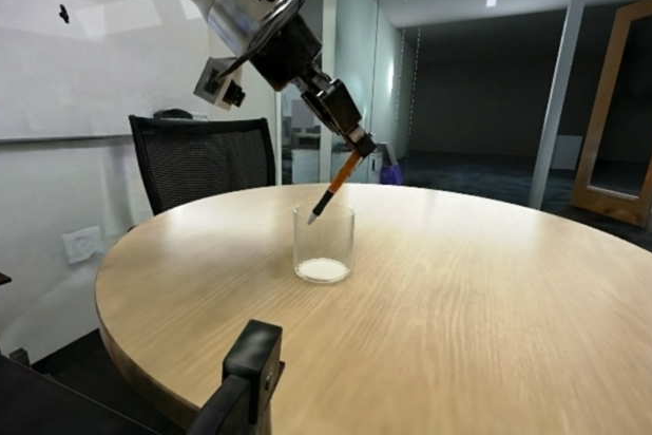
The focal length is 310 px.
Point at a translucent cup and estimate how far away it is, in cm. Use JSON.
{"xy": [331, 232], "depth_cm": 38.1}
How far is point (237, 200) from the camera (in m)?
0.823
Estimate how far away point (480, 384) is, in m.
0.251
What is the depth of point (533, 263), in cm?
47.2
